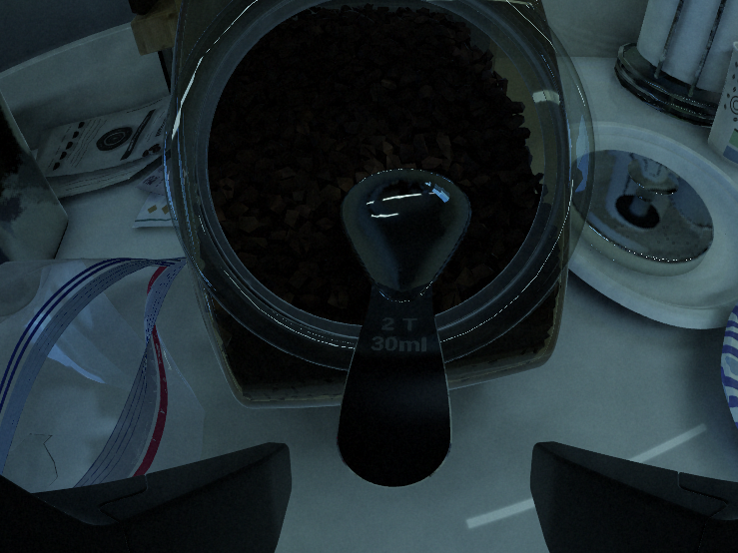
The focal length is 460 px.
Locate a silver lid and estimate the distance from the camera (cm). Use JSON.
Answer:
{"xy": [634, 223], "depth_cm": 28.0}

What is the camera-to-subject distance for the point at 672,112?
0.418m

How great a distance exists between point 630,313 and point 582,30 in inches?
16.03

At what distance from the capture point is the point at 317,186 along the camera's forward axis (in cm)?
19.9

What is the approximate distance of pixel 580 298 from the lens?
26.8cm

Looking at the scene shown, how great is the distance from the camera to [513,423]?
22.1 centimetres

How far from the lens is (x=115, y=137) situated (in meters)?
0.407

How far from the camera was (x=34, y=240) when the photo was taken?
11.40 inches

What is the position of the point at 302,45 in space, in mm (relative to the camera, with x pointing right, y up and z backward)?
(-37, 122, -220)

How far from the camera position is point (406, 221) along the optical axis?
0.583 feet

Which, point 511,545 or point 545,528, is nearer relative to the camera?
point 545,528

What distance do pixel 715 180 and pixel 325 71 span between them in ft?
1.127

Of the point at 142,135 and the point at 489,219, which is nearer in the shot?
the point at 489,219

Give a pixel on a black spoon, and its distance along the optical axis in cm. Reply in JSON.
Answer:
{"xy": [411, 406], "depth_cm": 10.8}

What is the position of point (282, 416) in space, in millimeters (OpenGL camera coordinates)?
(-47, -74, -232)

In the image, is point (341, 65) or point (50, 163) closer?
point (341, 65)

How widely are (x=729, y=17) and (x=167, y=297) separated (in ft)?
1.861

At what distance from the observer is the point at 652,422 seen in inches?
8.32

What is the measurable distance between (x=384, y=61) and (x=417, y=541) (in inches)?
9.34
